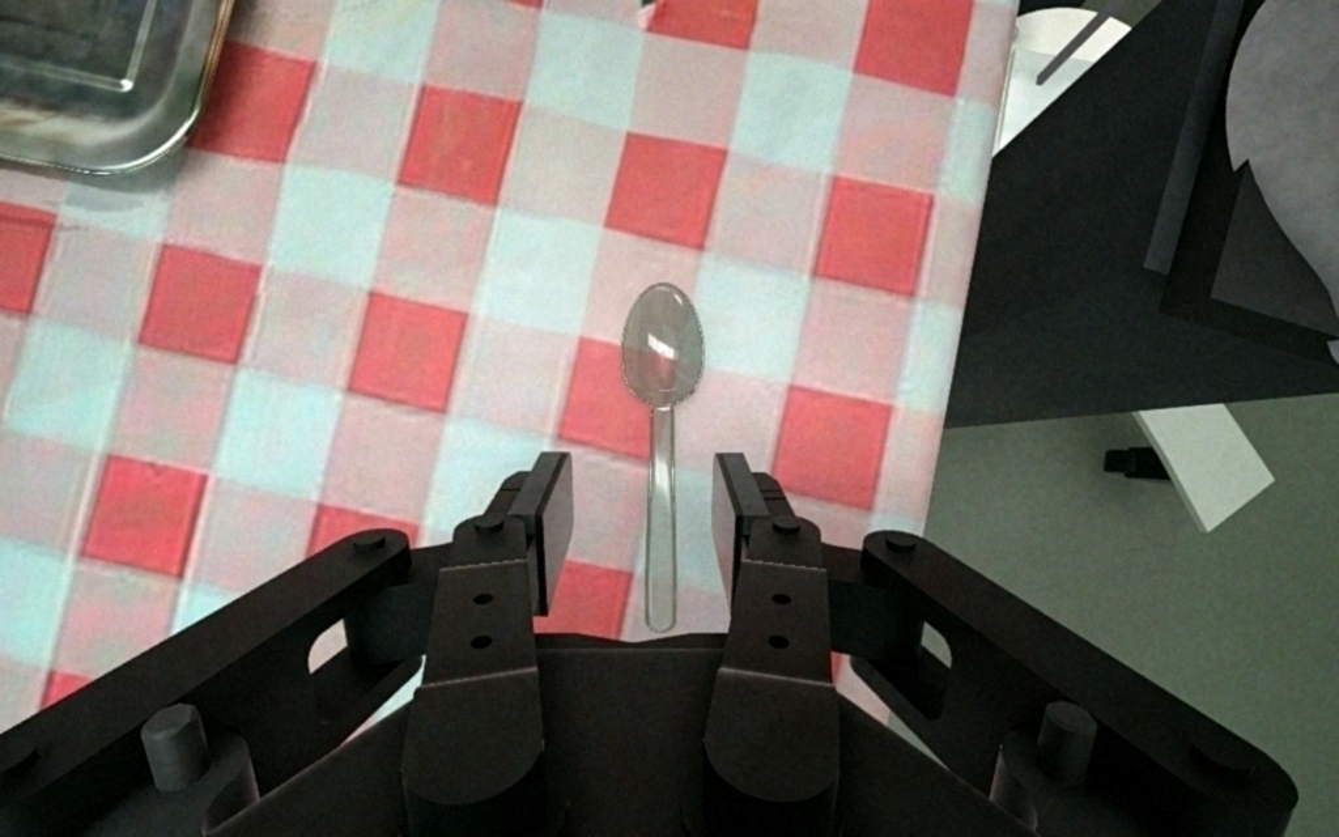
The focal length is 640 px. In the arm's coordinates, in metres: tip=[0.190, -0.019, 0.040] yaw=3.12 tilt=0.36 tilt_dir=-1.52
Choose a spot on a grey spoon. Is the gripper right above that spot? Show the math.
Grey spoon: at (670, 311)
Going straight down, the gripper lands at: (651, 484)
Gap right in the picture ≈ 0.007 m
Gap up in the picture ≈ 0.063 m
Picture right, in the arm's axes = (cos(yaw), sin(yaw)) = (cos(3.12), sin(3.12)) = (-1.000, 0.022)
Picture up, in the arm's axes = (-sin(yaw), cos(yaw)) = (-0.022, -1.000)
Move = gap right * picture right + gap up * picture up = 0.007 * (-1.000, 0.022) + 0.063 * (-0.022, -1.000) = (-0.008, -0.063) m
Target = tip + move = (0.190, -0.019) + (-0.008, -0.063) = (0.182, -0.082) m
Length of the move = sqrt((-0.008)^2 + (-0.063)^2) = 0.064 m
Lined up (within 0.02 m)? 0.064 >= 0.02, so no
